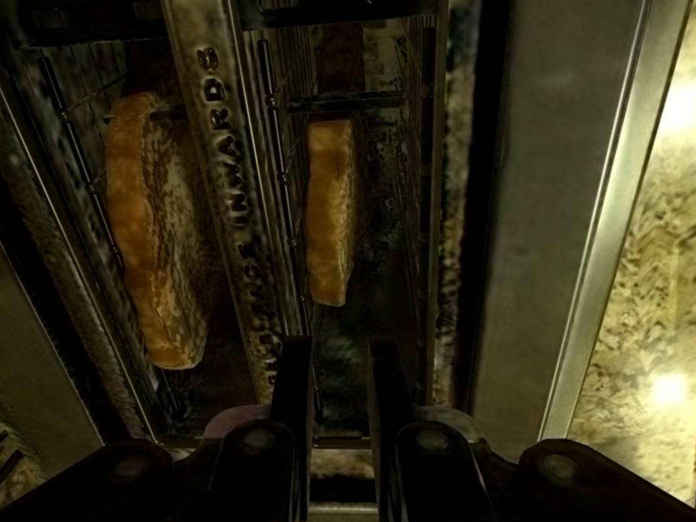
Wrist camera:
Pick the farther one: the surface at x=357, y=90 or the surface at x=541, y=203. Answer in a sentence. Of the surface at x=357, y=90 and the surface at x=541, y=203, the one farther from the camera is the surface at x=357, y=90.
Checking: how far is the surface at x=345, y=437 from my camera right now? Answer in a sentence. The camera sees the surface at x=345, y=437 at a depth of 0.176 meters.
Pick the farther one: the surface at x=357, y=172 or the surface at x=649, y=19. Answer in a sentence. Between the surface at x=649, y=19 and the surface at x=357, y=172, the one that lies farther from the camera is the surface at x=357, y=172.
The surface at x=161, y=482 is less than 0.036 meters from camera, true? No
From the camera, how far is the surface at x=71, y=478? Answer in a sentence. The surface at x=71, y=478 sits 0.070 meters from the camera.
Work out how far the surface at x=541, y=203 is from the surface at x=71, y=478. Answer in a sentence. The distance from the surface at x=541, y=203 to the surface at x=71, y=478 is 0.097 meters.
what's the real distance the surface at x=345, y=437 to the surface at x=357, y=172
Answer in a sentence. The distance of the surface at x=345, y=437 from the surface at x=357, y=172 is about 0.094 meters.
